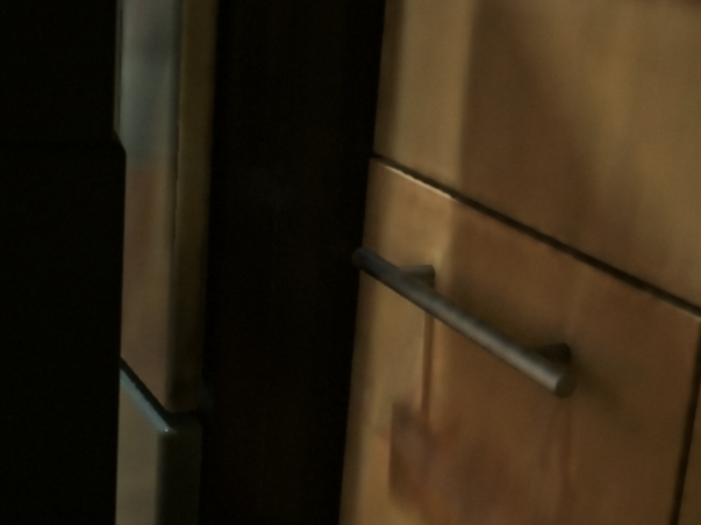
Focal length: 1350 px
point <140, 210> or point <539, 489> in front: point <539, 489>
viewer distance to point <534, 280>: 0.644 m
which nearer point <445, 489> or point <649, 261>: point <649, 261>
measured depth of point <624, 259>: 0.582 m
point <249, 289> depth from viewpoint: 0.796 m
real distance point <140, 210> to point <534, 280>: 0.283 m
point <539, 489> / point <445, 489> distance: 0.093 m
